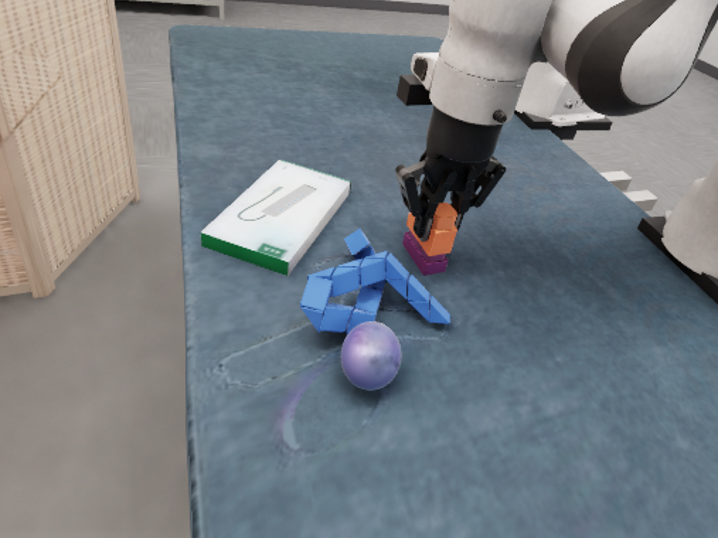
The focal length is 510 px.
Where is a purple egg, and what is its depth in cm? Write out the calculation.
Location: (381, 347)
Opposite edges: (371, 321), (371, 390)
Size in the image = 390 - 321 = 69 px
Actual size ≈ 6.1 cm
Depth = focal length * actual size / size in the image = 510 * 6.1 / 69 = 45.1 cm
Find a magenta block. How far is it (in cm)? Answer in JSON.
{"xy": [425, 266], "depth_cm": 62.4}
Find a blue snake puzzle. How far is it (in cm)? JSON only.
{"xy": [381, 265], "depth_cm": 54.7}
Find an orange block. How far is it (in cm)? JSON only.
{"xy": [439, 232], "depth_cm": 59.7}
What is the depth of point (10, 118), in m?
1.17
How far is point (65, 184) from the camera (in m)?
1.41
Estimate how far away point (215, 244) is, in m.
0.60
